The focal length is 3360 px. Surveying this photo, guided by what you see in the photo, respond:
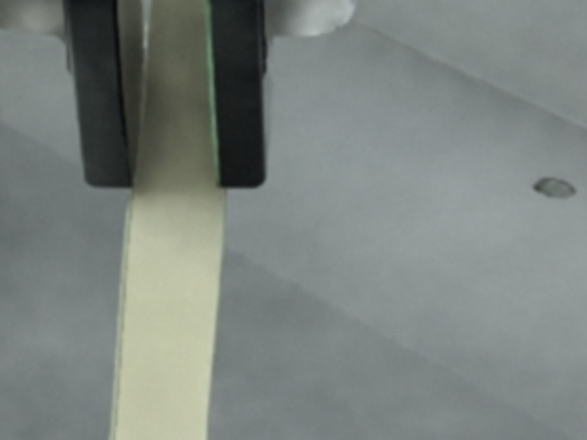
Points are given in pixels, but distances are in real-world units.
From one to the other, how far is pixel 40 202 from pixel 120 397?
1.608 feet

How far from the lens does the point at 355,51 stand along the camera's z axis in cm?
102.4

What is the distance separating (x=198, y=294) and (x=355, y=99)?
543 mm

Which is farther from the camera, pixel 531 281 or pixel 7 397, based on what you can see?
pixel 531 281

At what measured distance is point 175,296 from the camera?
45.4 cm

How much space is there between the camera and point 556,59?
0.975 metres

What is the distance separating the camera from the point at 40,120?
97.9 cm

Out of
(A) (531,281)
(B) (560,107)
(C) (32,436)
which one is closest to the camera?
(C) (32,436)

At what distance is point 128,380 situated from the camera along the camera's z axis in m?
0.447

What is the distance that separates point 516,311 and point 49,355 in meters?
0.123

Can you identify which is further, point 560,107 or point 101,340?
point 560,107

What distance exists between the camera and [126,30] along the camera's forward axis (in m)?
0.448

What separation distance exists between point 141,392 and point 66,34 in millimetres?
48

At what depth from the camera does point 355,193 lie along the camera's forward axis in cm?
93.9

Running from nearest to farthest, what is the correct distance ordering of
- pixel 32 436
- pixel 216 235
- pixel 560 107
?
1. pixel 216 235
2. pixel 32 436
3. pixel 560 107

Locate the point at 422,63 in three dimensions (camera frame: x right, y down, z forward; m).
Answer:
(0.039, -0.047, 1.016)

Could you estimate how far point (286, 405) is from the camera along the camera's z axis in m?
0.835

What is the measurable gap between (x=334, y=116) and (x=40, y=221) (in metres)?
0.106

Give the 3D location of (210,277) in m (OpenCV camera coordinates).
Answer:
(-0.011, 0.008, 0.455)

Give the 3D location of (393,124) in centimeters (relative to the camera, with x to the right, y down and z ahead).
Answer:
(2.9, -2.8, 97.9)

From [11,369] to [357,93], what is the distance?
189 millimetres

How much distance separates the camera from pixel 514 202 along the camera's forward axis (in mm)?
935

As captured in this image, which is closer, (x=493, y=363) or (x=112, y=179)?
(x=112, y=179)
